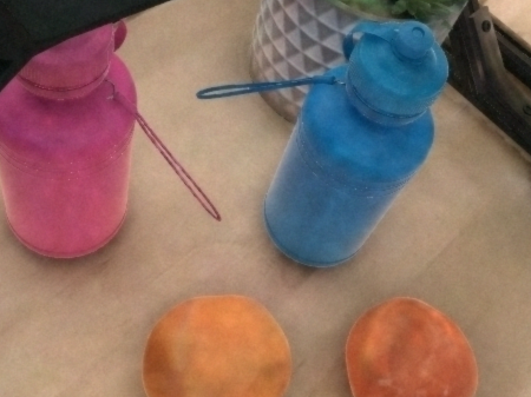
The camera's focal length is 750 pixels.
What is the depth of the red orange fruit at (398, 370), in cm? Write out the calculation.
Actual size ≈ 7.0 cm
Edge pixels: (352, 394), (465, 338)
Size in pixels = sqrt((465 - 352)^2 + (394 - 338)^2) = 126 px
Distance from the camera = focal length * actual size / size in pixels = 750 * 7.0 / 126 = 41.7 cm
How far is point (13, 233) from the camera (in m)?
0.46
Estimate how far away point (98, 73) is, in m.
0.34
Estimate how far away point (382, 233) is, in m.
0.51
